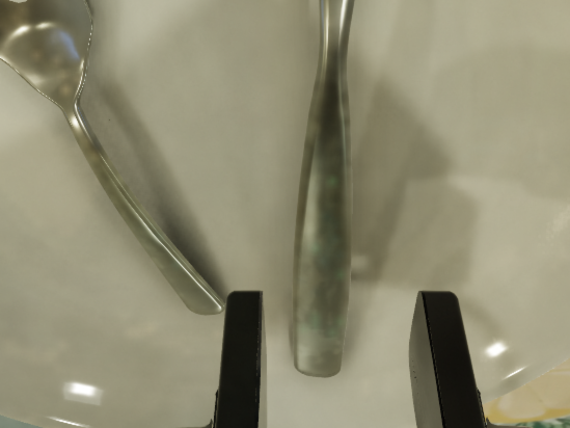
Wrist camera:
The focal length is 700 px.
The depth offset of the silver fork at (322, 310) relative to the point at (399, 68) is 1 in.
The depth offset of the point at (32, 340) relative to the silver utensil at (37, 44) is 2 in.
The depth offset of the point at (561, 219) relative to the point at (432, 42) is 1 in.
A straight line from the silver fork at (322, 310) to the silver utensil at (37, 44) would be 4 in long.
From where the picture was taken, the point at (141, 115) is about 6 in away.
